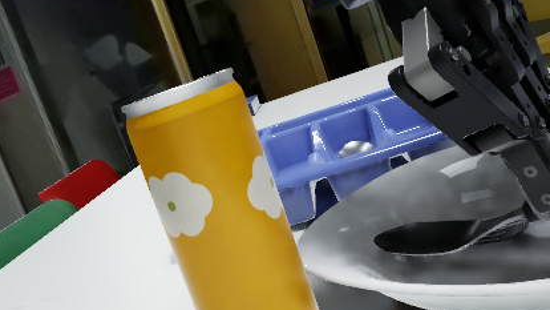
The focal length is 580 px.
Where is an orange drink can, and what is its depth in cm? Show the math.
Position in the image: (225, 161)
Opposite edges: (171, 246), (282, 207)
Span in the image = √((282 − 171)² + (246 − 207)²) = 118 px
Actual span ≈ 5.5 cm
Depth = focal length × actual span ÷ span in the image = 580 × 5.5 ÷ 118 = 27.0 cm
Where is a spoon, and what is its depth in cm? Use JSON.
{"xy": [441, 240], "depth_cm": 31.7}
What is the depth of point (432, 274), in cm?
31.7
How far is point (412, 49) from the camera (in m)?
0.228
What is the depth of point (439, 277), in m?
0.311
